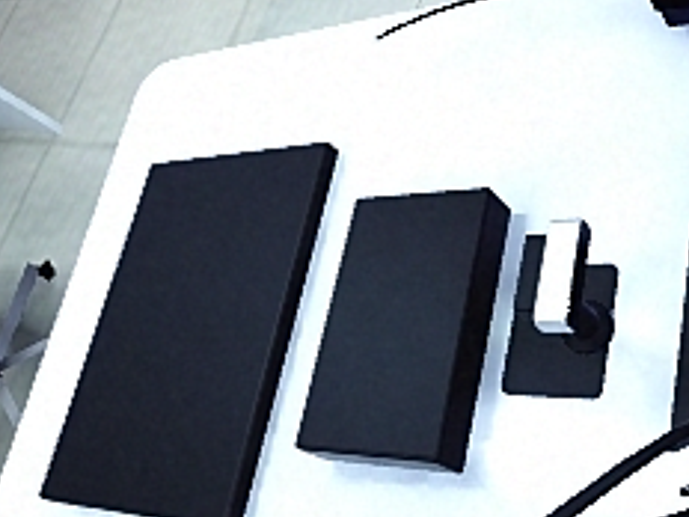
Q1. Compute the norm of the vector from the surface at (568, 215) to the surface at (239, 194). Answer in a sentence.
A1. The straight-line distance between the surface at (568, 215) and the surface at (239, 194) is 36.7 centimeters.

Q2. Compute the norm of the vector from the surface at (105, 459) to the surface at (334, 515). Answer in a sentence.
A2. The straight-line distance between the surface at (105, 459) and the surface at (334, 515) is 27.1 centimeters.

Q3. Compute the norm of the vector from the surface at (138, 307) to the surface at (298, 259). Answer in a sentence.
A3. The straight-line distance between the surface at (138, 307) and the surface at (298, 259) is 20.5 centimeters.

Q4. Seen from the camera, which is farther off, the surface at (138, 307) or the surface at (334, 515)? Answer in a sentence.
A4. Of the surface at (138, 307) and the surface at (334, 515), the more remote from the camera is the surface at (138, 307).

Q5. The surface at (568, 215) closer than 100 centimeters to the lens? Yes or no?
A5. Yes

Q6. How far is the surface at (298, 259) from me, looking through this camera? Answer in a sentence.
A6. Along the camera's viewing axis, the surface at (298, 259) is 87.1 centimeters out.

